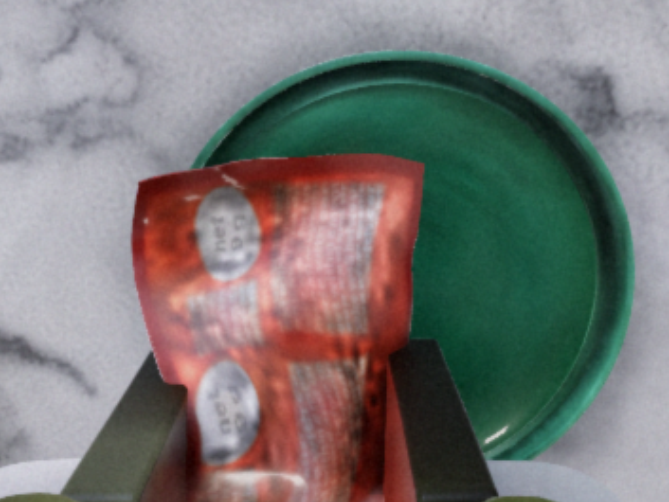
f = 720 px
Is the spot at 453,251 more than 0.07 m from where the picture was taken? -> yep
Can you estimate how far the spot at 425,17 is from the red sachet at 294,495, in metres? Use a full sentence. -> The Euclidean distance from the red sachet at 294,495 to the spot at 425,17 measures 0.083 m.
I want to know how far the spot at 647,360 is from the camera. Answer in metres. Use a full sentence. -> Seen from the camera, the spot at 647,360 lies at a depth of 0.143 m.
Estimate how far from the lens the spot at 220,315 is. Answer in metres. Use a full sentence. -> Measured from the camera, the spot at 220,315 is 0.085 m away.
